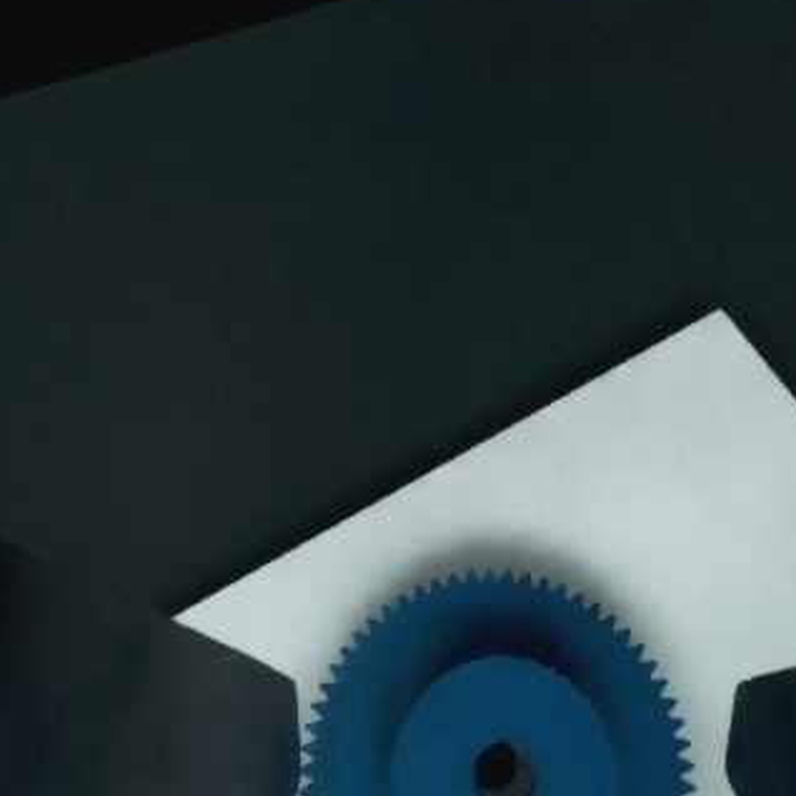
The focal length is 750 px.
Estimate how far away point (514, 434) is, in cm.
14.9
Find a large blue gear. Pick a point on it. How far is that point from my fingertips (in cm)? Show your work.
Where the fingertips would meet: pixel (514, 721), depth ~ 8.0 cm
Large blue gear: pixel (607, 699), depth ~ 12.2 cm
Ahead = object depth - fingertip depth = 12.2 - 8.0 = 4.2 cm
Right of the fingertips ~ 2.0 cm
Down from the fingertips ~ 1.4 cm
Distance = sqrt(ahead**2 + right**2 + down**2) = sqrt(4.2**2 + 2.0**2 + 1.4**2) = 4.9 cm
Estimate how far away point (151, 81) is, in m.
0.19
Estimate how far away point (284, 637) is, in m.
0.14
